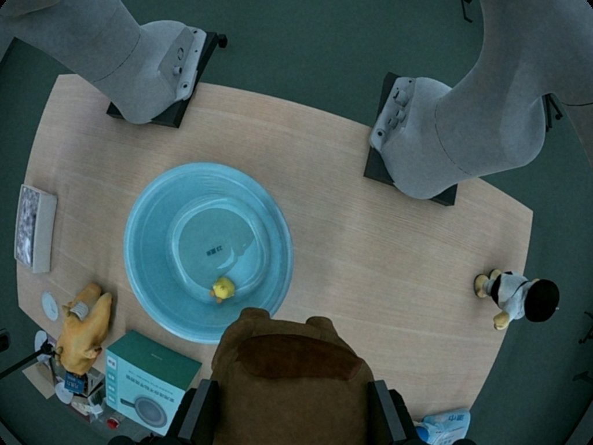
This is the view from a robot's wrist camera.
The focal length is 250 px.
Relative to the camera, the mottled rectangular block at x=29, y=215 sits at a depth of 33.3 cm.
Relative to the camera, pixel x=371, y=412 sits at a depth of 8.7 cm.
Relative to the camera, the teal cardboard box at x=148, y=397 sits at a depth of 29.7 cm.
Relative to the camera, pixel x=277, y=226 sits at a depth of 31.0 cm.
Relative to the camera, the small yellow toy at x=220, y=289 sits at a depth of 35.8 cm.
